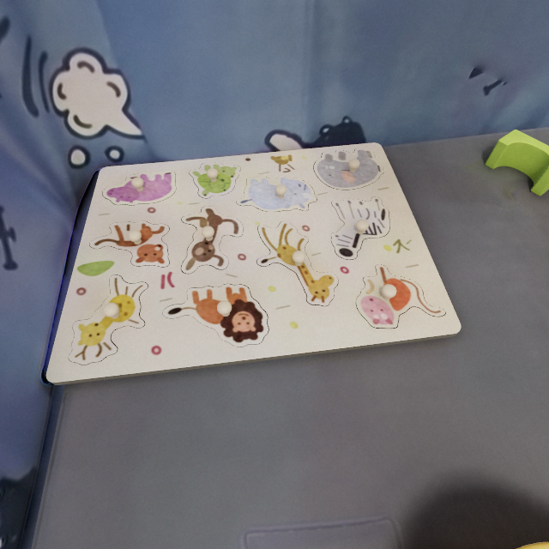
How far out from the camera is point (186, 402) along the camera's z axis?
23.0 centimetres

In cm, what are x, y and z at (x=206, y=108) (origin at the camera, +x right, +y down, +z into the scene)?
(-6.4, -15.6, 33.6)

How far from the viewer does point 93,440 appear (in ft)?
0.72

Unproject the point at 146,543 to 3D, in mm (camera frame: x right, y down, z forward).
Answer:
(-68, 142, 189)

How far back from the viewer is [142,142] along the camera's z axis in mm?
361

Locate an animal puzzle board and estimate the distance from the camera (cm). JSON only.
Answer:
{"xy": [84, 293], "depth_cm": 27.1}

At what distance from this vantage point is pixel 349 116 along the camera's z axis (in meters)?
0.36

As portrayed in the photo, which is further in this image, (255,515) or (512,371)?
(512,371)

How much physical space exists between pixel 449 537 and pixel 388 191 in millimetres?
258

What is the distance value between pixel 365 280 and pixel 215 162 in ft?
0.63

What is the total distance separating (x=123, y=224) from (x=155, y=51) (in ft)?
0.48

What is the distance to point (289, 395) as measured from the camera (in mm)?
232

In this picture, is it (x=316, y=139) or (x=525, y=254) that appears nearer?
(x=525, y=254)

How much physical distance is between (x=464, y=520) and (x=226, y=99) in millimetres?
356

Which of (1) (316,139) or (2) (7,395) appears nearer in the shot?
(2) (7,395)

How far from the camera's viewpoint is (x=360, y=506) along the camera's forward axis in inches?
7.76

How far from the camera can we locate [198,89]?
1.054 feet

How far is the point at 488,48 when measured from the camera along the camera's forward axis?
0.33 metres
